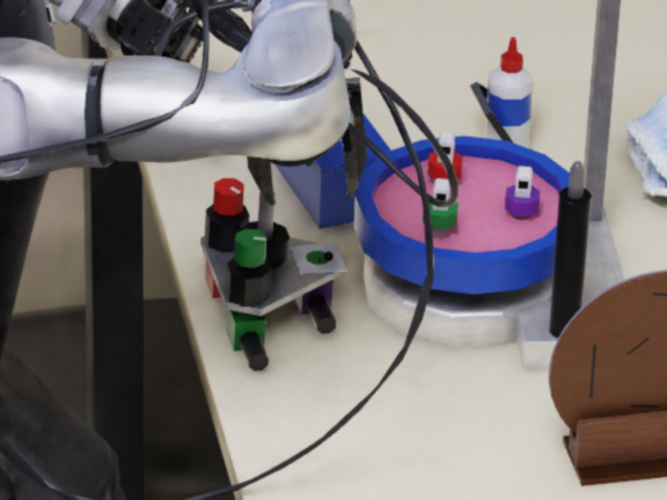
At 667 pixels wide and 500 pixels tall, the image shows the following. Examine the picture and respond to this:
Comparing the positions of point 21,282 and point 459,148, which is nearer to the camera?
point 459,148

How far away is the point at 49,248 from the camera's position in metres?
3.786

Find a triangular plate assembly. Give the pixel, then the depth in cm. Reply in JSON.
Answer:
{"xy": [240, 263], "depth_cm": 244.5}

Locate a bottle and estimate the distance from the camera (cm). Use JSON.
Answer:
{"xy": [507, 123], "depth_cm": 267.9}

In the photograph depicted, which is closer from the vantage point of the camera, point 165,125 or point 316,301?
point 165,125

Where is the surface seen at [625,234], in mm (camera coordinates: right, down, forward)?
(216, -12, 2619)

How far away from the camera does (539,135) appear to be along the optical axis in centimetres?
272.8

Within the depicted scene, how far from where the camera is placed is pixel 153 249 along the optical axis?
381.4cm

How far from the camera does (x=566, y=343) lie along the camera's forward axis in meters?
2.324

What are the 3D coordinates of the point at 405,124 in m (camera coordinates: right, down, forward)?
(0.056, -0.097, 2.736)

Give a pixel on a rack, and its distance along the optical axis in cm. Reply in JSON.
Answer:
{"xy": [611, 442], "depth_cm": 237.0}

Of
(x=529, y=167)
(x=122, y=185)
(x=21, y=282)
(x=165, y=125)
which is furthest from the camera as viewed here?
(x=21, y=282)

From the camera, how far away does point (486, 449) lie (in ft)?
7.867

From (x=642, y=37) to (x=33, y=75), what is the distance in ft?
2.663

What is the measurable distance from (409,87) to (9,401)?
418 millimetres

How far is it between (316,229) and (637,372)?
0.351 meters

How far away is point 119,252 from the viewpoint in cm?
322.7

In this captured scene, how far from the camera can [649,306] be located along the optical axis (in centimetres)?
232.1

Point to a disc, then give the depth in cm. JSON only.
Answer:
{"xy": [630, 342], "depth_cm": 233.5}

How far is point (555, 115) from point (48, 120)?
0.679 m

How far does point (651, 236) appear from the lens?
2617 mm
